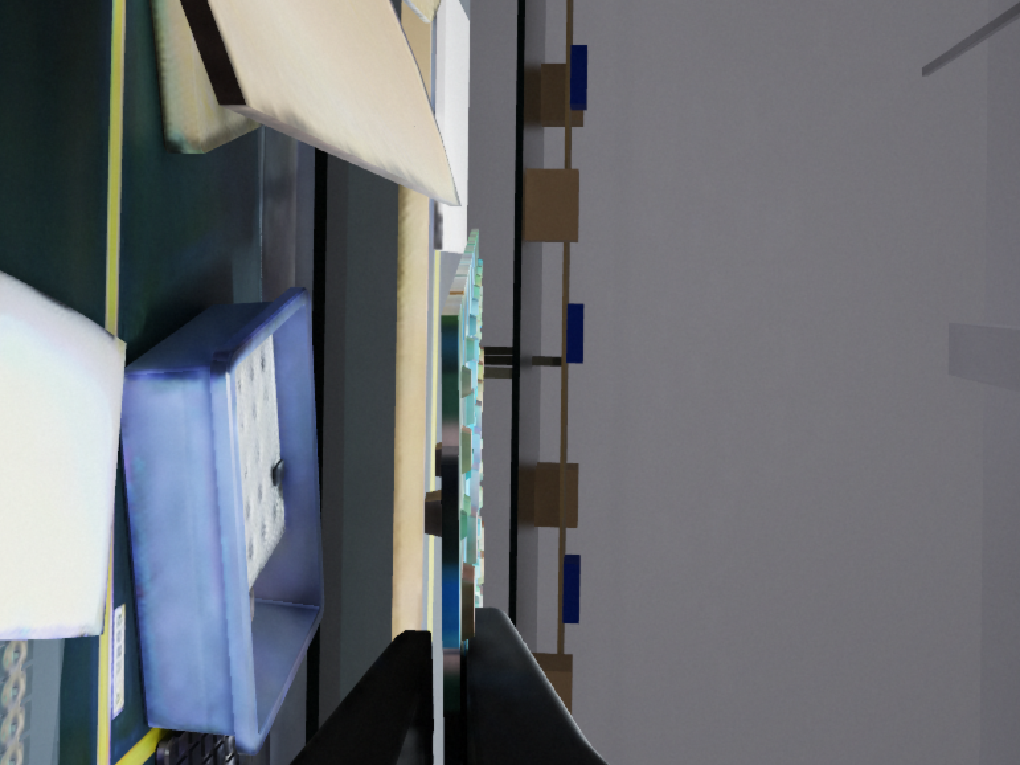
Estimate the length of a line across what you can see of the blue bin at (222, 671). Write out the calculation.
Physical span ≈ 27.2 cm
Opposite edges: (212, 305), (232, 735)
Apparent span = √((232 − 212)² + (735 − 305)²) = 430 px
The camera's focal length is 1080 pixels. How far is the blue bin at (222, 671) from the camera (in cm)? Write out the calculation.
Depth = focal length × physical span / apparent span = 1080 × 27.2 / 430 = 68.3 cm
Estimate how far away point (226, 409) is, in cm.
61.0
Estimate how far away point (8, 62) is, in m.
0.508
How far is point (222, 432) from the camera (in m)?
0.613
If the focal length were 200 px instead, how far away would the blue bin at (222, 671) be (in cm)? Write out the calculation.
Depth = focal length × physical span / apparent span = 200 × 27.2 / 430 = 12.7 cm
